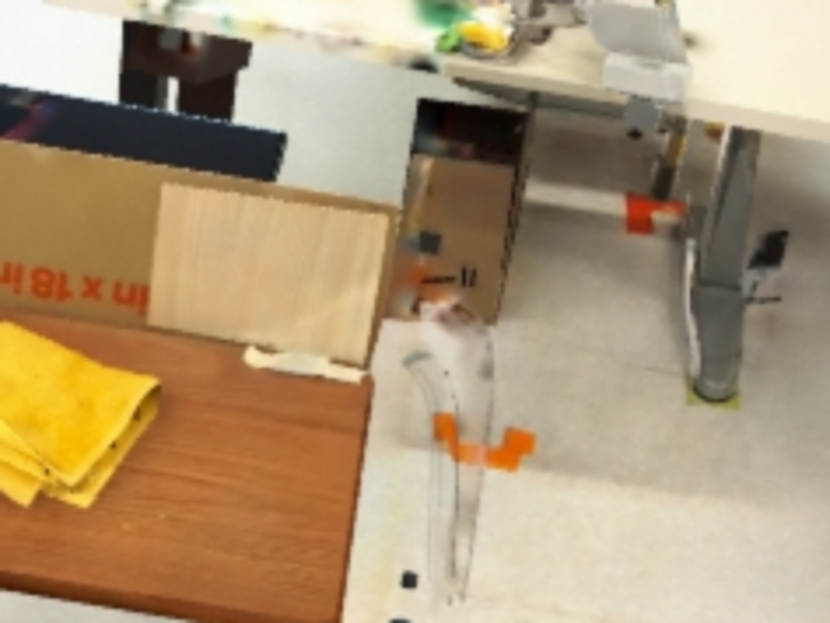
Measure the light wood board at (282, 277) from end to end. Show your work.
Actual size: about 21.5 cm
Edge pixels: (154, 258), (377, 291)
Size in the image = sqrt((377 - 154)^2 + (291 - 258)^2) = 225 px
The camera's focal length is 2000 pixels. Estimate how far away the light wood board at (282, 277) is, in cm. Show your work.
Depth = focal length * actual size / size in the image = 2000 * 21.5 / 225 = 191.1 cm
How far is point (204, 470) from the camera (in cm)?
175.9
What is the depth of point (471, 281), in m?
3.152
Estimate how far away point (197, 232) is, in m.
1.886
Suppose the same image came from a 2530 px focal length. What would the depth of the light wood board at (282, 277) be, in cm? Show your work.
Depth = focal length * actual size / size in the image = 2530 * 21.5 / 225 = 241.8 cm
